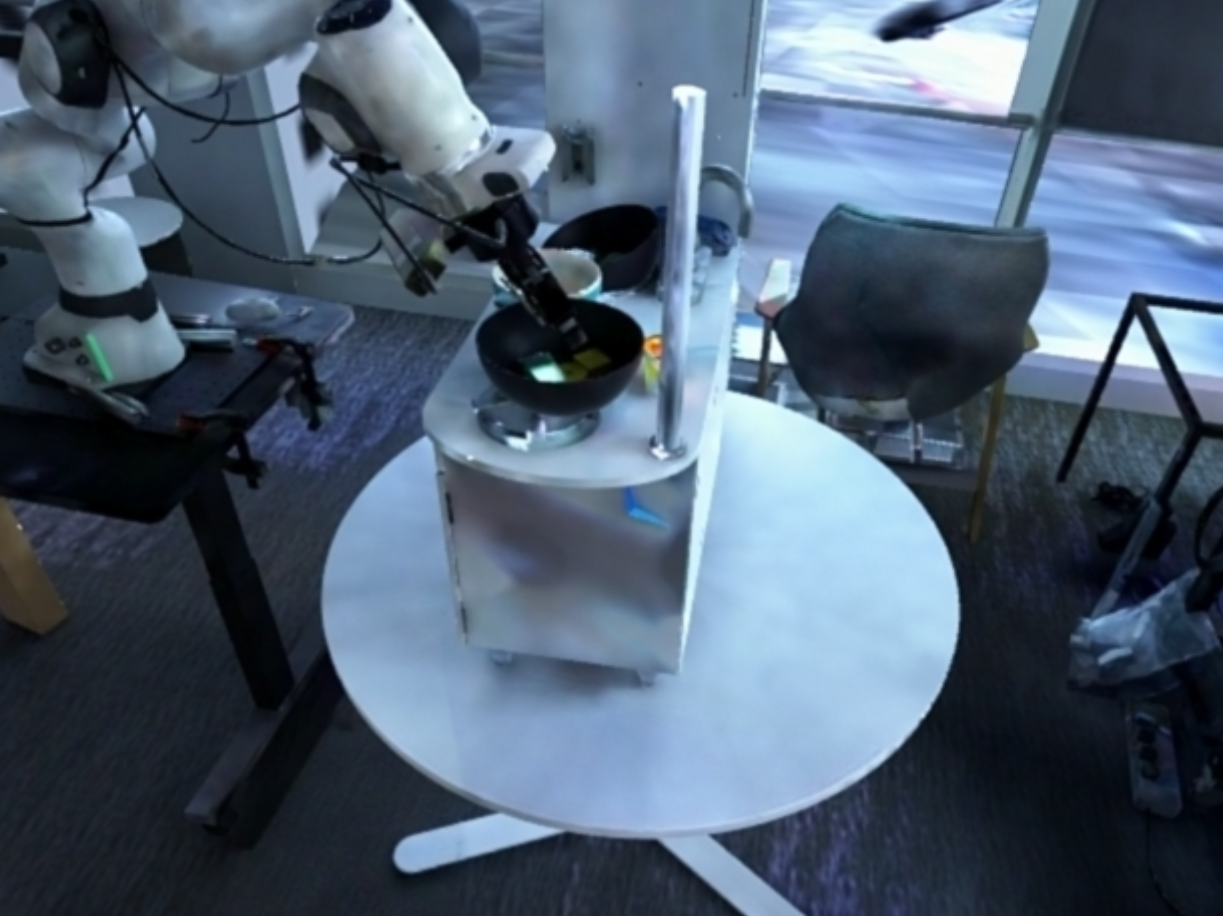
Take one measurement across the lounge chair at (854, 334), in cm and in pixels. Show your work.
Actual size ~ 75.2 cm
Edges: (756, 302), (1006, 384)
Apparent size = sqrt((1006 - 756)**2 + (384 - 302)**2) = 263 px
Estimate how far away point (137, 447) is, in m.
1.36
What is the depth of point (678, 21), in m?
1.17
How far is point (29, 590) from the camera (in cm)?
210.1
